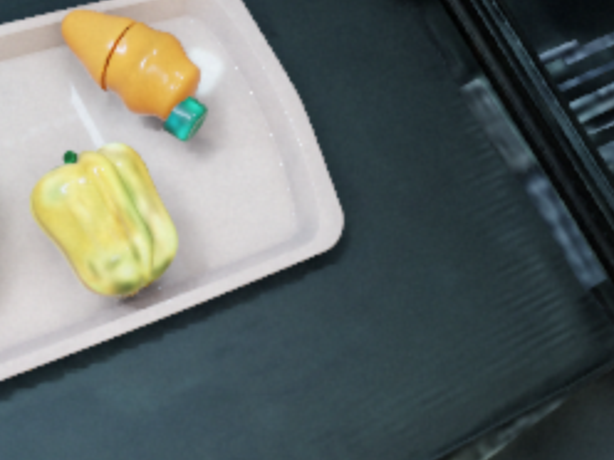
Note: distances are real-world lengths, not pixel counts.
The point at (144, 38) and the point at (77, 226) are 93mm apart.
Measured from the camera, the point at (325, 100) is 397mm away.
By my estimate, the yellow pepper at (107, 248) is 285mm from the camera.
